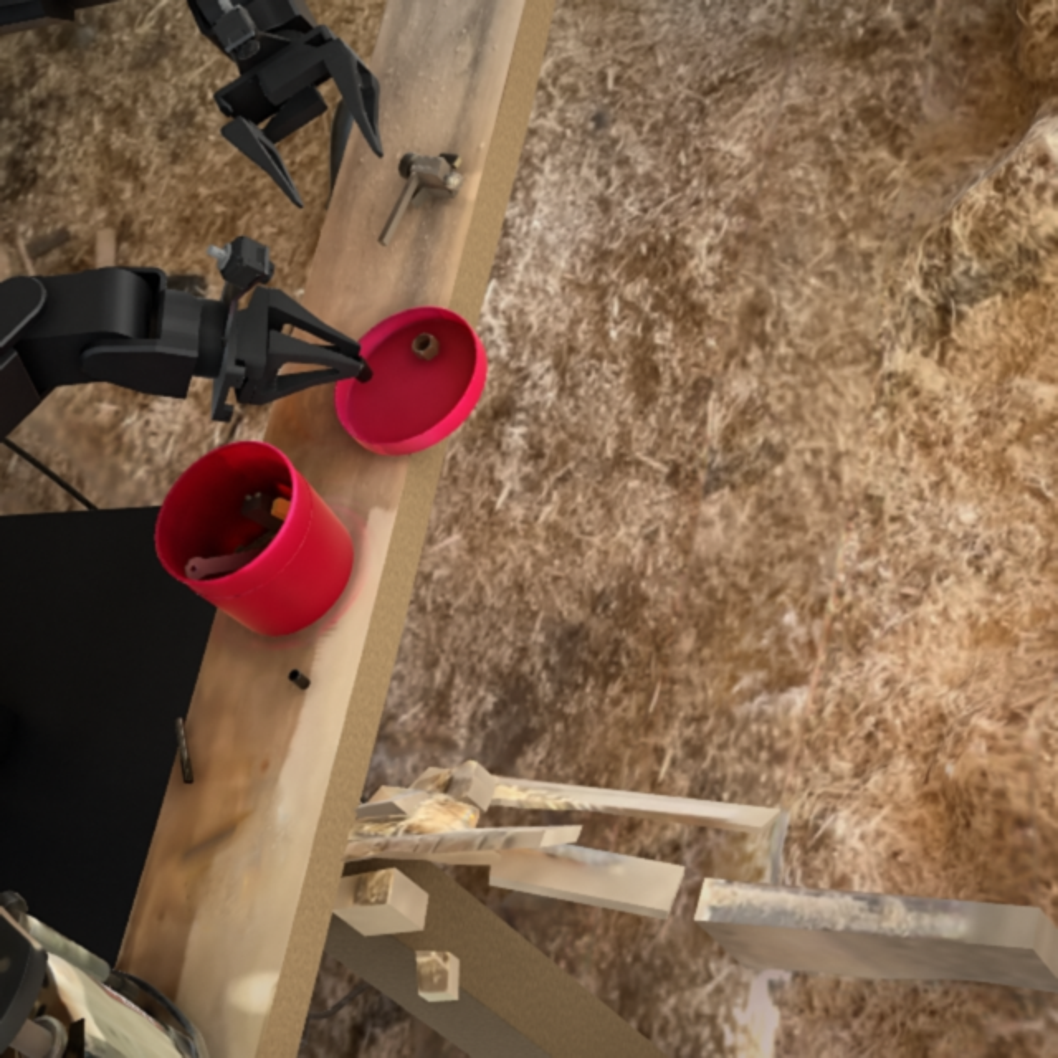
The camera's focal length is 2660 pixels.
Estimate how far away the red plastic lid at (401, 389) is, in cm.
197.8
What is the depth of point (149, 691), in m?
2.53
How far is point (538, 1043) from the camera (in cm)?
208.9
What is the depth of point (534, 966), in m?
2.09
